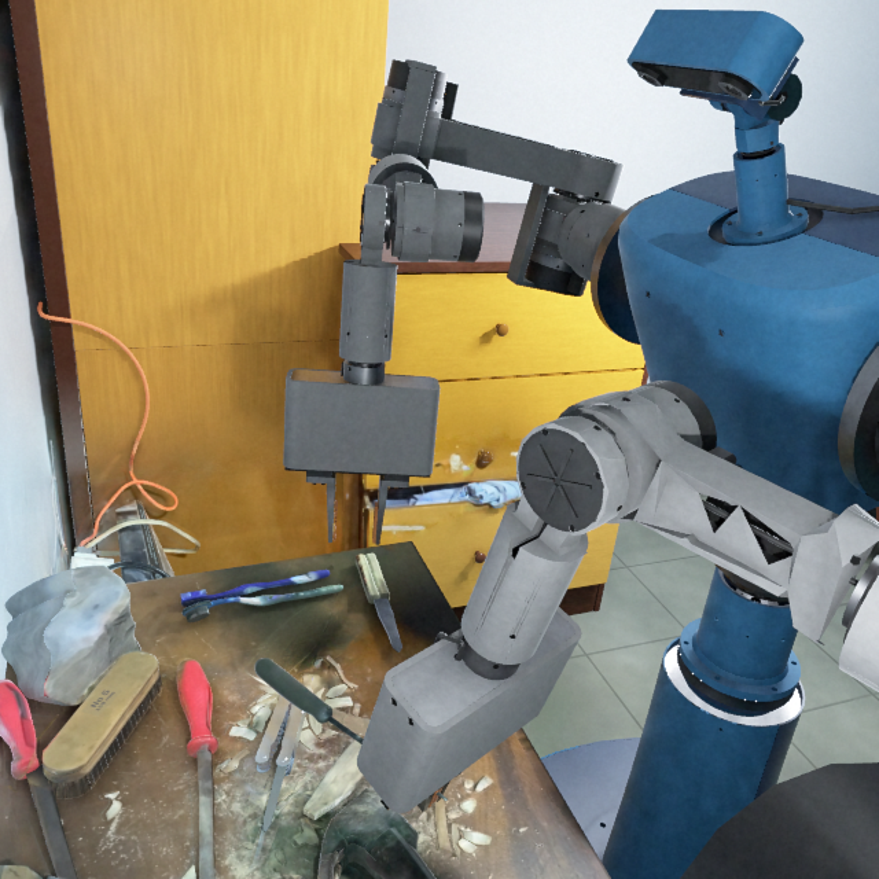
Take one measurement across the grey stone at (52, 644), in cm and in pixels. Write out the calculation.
Real size: about 13.3 cm
Endpoints: (11, 666), (130, 606)
Apparent size = sqrt((130 - 11)^2 + (666 - 606)^2) = 133 px
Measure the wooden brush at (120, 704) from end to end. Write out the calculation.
Real size: about 13.9 cm
Endpoints: (52, 788), (157, 659)
Apparent size = sqrt((157 - 52)^2 + (788 - 659)^2) = 166 px
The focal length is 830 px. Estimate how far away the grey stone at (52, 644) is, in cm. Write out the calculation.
Depth = focal length * real size / apparent size = 830 * 13.3 / 133 = 83.0 cm
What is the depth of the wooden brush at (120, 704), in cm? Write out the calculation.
Depth = focal length * real size / apparent size = 830 * 13.9 / 166 = 69.5 cm
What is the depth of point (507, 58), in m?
2.027
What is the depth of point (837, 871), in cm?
9.7
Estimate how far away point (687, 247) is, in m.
0.707
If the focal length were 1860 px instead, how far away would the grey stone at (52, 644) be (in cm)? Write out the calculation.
Depth = focal length * real size / apparent size = 1860 * 13.3 / 133 = 186.0 cm
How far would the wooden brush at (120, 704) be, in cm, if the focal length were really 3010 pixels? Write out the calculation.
Depth = focal length * real size / apparent size = 3010 * 13.9 / 166 = 252.0 cm
